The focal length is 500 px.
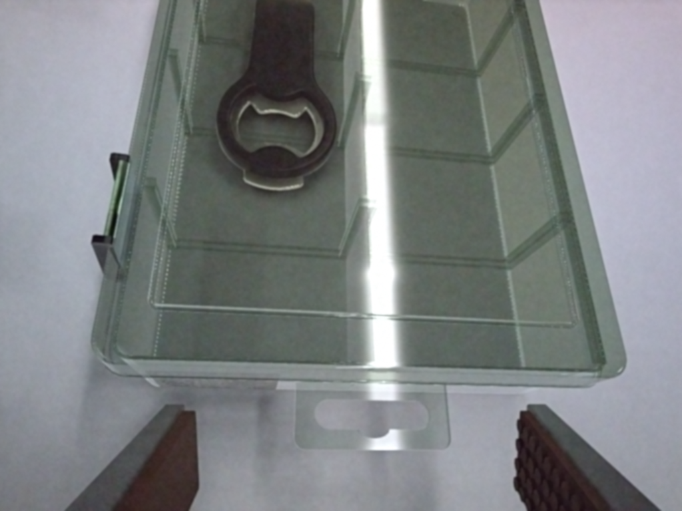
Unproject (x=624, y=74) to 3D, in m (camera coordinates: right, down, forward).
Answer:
(0.142, -0.091, 0.252)

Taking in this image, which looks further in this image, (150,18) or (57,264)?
(150,18)

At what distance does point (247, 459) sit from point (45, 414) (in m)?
0.06

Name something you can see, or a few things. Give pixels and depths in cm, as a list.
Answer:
- grey-green plastic organizer box (387, 128): 15.2 cm

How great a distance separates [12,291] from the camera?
160 mm

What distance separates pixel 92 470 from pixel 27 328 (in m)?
0.05

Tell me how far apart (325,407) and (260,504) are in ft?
0.11

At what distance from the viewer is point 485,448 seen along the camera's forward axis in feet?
0.54

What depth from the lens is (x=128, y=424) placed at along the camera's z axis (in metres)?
0.15

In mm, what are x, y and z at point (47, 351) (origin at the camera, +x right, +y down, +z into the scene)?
(-90, 30, 154)

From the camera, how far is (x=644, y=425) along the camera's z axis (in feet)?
0.58

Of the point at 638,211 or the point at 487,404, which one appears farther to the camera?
the point at 638,211

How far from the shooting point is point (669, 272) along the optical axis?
0.677 ft

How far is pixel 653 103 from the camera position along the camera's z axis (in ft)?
0.81

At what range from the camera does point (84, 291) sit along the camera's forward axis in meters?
0.16

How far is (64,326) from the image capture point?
0.518 feet

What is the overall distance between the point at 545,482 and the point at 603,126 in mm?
190

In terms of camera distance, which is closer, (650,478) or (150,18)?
(650,478)
